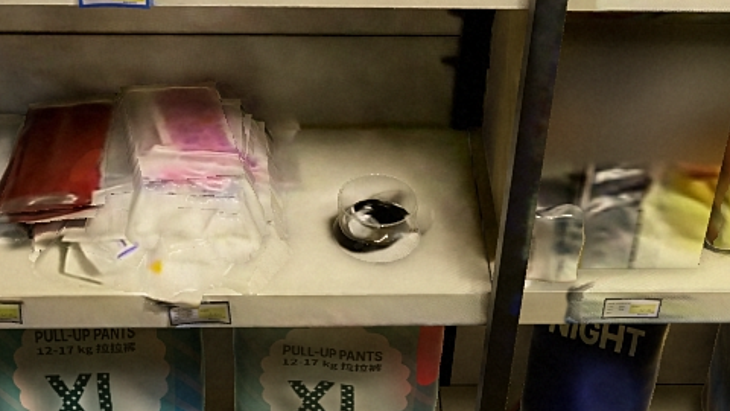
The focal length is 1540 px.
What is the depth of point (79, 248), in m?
1.663
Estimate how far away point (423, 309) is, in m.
1.690
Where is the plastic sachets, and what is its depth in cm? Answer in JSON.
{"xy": [165, 265], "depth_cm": 165.1}
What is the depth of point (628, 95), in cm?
157.4
